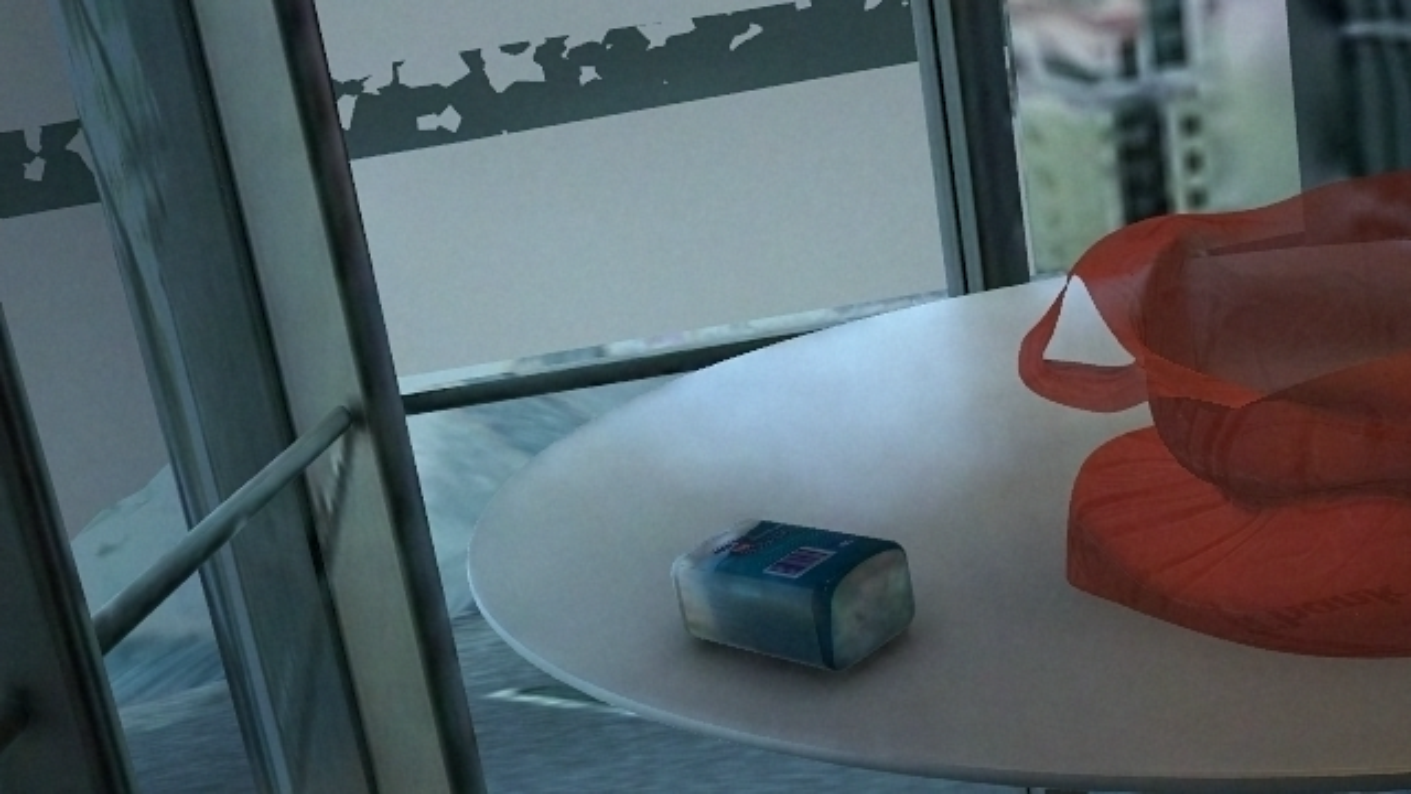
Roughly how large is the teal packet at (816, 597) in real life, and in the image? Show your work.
Physical size ~ 10.6 cm
Edge pixels: (672, 574), (914, 614)
Size in pixels = sqrt((914 - 672)**2 + (614 - 574)**2) = 245 px
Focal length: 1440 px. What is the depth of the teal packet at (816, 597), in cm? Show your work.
Distance = focal length * physical size / size in pixels = 1440 * 10.6 / 245 = 62.3 cm
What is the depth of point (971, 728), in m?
0.520
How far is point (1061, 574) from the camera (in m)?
0.643
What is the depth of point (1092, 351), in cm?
102.4
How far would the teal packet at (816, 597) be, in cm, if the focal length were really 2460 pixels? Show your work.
Distance = focal length * physical size / size in pixels = 2460 * 10.6 / 245 = 106.4 cm
